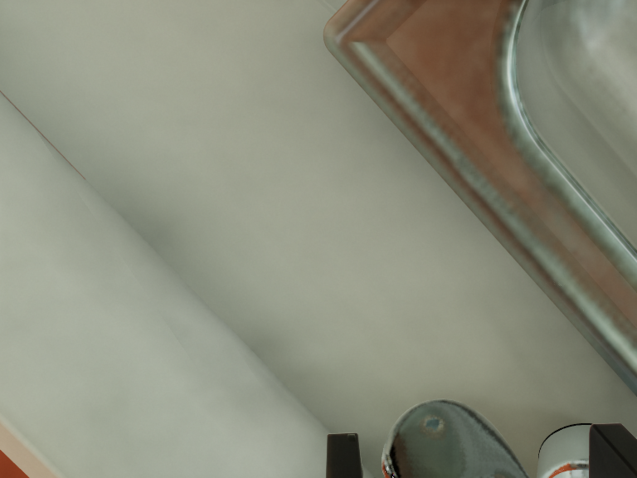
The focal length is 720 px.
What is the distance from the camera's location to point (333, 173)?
0.878 feet

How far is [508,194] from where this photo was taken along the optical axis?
246 millimetres

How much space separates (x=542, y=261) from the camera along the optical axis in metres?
0.251

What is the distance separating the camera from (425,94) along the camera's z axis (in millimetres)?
240

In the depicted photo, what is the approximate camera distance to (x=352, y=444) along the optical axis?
154 millimetres

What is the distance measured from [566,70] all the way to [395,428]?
183 millimetres

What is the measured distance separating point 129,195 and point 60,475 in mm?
120

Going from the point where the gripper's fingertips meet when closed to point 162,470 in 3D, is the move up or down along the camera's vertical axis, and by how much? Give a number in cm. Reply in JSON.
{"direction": "down", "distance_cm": 3.3}

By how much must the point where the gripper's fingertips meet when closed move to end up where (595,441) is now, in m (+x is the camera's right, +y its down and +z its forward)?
(0.025, -0.007, -0.009)

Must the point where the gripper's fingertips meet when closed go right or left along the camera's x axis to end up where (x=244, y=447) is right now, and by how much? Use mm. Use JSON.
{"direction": "left", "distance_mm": 65}

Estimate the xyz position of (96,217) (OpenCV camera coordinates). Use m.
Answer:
(-0.094, -0.009, 0.304)

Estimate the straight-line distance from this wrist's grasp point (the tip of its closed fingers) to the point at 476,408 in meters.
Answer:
0.132

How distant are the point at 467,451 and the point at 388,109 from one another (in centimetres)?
11.5

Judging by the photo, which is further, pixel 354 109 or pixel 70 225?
pixel 70 225

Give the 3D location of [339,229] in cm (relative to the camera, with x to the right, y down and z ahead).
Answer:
(0.8, -0.4, 27.8)

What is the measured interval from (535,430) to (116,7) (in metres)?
0.231

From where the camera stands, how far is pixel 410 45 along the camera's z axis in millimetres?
235

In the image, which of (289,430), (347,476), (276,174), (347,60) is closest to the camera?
(347,476)

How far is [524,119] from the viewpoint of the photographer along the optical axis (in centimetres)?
23.5

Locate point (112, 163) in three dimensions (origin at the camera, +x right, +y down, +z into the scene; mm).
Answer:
(-87, -32, 302)

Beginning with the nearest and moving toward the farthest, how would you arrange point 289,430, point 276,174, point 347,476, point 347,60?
point 347,476
point 347,60
point 276,174
point 289,430

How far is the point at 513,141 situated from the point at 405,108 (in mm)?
38

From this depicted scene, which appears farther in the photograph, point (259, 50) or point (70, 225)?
point (70, 225)

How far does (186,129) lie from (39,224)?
0.225 feet

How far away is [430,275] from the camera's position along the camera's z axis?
0.895ft

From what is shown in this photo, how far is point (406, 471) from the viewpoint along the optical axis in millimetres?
181
